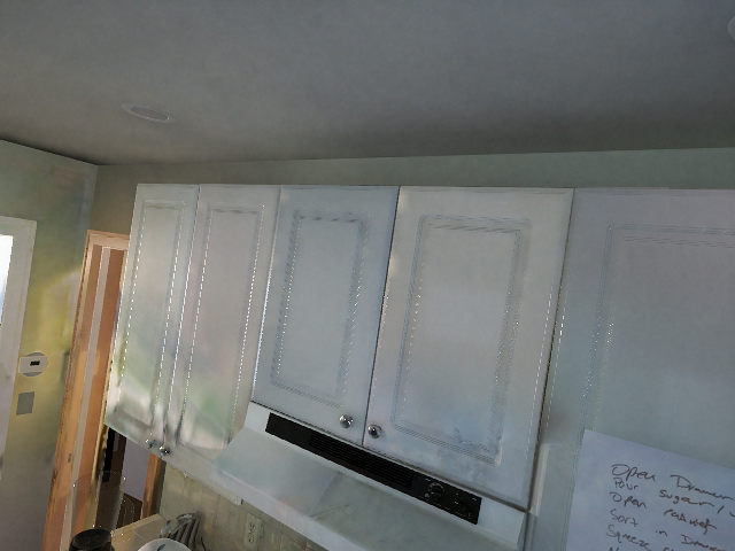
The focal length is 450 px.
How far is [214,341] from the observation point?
1.37 metres

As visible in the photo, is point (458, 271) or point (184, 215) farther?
point (184, 215)

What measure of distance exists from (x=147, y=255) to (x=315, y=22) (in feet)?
3.87

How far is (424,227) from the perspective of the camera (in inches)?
39.40

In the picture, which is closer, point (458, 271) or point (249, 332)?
point (458, 271)

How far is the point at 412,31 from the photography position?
0.70 m

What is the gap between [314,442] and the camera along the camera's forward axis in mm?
1106

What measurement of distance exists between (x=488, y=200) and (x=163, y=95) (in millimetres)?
868

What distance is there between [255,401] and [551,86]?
1029mm

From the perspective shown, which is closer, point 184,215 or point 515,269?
point 515,269

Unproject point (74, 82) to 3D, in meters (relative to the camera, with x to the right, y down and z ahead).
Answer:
(-0.752, -0.496, 1.163)

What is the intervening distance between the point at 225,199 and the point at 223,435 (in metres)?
0.70

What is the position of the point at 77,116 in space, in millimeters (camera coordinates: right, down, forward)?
(-960, -527, 1502)

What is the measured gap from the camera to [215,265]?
4.582ft

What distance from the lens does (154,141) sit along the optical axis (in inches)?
67.37

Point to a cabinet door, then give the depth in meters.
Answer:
(161, 234), 1.569 meters

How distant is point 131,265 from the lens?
5.443ft

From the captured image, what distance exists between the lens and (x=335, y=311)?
3.647 ft
